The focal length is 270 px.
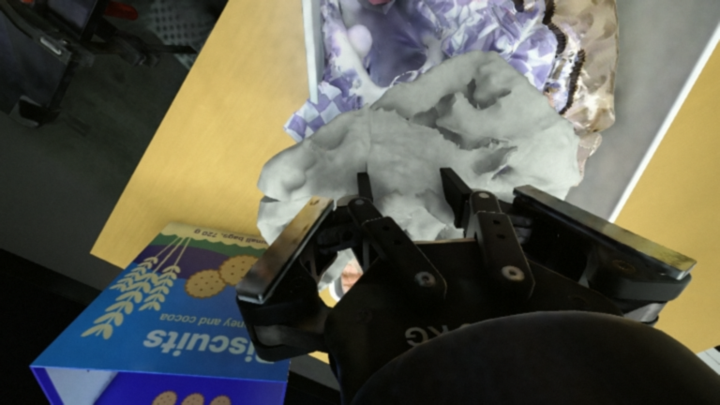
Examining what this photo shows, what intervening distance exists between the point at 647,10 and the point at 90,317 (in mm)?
619

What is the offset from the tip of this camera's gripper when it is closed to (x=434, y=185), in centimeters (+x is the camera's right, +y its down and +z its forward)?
(1.7, 0.2, -1.4)

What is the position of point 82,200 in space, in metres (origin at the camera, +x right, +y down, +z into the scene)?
(-1.320, -0.011, 1.260)

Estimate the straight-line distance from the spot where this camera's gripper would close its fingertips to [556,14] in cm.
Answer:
19.5

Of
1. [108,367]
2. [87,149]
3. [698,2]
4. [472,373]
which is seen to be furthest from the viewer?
[87,149]

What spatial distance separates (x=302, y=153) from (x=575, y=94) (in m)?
0.248

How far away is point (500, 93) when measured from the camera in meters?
0.160

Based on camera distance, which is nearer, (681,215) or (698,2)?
(698,2)

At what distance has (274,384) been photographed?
0.411 meters

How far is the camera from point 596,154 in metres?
0.275

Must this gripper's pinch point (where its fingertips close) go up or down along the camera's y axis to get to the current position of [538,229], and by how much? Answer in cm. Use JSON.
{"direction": "down", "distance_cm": 2.5}

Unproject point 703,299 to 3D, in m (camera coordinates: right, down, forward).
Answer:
(0.758, 0.214, 0.585)

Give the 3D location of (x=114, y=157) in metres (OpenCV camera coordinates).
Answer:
(-1.072, -0.195, 1.159)

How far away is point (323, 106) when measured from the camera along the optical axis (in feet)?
0.672

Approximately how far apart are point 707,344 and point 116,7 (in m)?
1.431

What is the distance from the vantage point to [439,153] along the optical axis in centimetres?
16.7

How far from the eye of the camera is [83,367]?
25.4 centimetres

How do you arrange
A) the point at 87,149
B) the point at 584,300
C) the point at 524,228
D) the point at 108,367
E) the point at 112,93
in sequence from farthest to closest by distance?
the point at 87,149 → the point at 112,93 → the point at 108,367 → the point at 524,228 → the point at 584,300

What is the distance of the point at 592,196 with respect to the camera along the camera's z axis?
282 millimetres

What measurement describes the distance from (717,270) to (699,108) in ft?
1.326

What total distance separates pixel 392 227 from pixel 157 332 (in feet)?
1.097

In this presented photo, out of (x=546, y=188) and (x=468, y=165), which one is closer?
(x=468, y=165)

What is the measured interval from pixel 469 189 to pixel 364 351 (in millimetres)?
101

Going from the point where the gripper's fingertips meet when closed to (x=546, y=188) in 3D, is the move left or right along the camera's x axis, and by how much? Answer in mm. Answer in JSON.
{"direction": "right", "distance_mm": 116}

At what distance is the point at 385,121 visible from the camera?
0.164m

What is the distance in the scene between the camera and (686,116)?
378mm

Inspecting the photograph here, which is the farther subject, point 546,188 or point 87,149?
point 87,149
